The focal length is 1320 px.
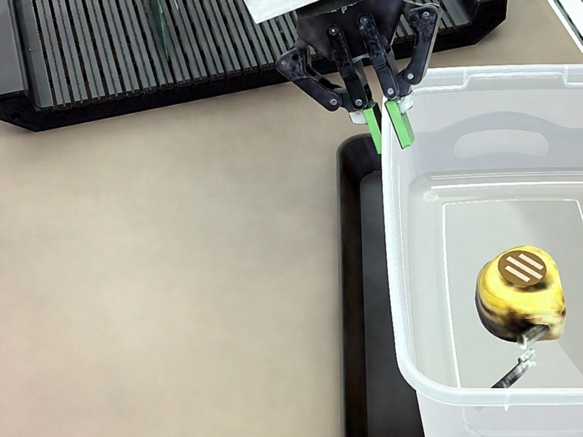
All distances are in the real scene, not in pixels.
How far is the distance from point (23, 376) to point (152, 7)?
0.42 m

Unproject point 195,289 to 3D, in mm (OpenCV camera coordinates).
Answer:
(-77, 57, 1065)

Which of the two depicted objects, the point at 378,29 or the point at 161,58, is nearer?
the point at 378,29

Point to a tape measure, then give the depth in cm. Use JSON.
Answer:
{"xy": [510, 287], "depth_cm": 96.4}

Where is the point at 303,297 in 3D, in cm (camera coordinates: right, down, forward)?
(0.9, 6.3, 105.4)

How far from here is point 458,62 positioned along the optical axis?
124.9cm

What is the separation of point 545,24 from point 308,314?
0.43 meters

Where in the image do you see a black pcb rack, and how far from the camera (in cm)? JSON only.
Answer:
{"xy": [28, 65], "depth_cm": 122.6}

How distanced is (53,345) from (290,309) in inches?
7.36

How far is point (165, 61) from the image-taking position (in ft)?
4.03

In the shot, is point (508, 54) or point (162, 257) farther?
point (508, 54)

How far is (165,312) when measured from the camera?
105.0 centimetres

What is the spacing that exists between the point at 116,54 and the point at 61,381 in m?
0.36

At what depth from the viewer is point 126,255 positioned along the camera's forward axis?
1.09 m

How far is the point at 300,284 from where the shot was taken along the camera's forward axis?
106.3cm

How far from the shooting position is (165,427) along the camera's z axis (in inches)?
38.28

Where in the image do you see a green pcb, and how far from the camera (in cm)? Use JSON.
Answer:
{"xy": [155, 12], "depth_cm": 124.1}

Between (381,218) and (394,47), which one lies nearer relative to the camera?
(381,218)

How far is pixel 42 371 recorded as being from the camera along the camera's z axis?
3.327 ft

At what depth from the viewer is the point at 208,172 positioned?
1.16m
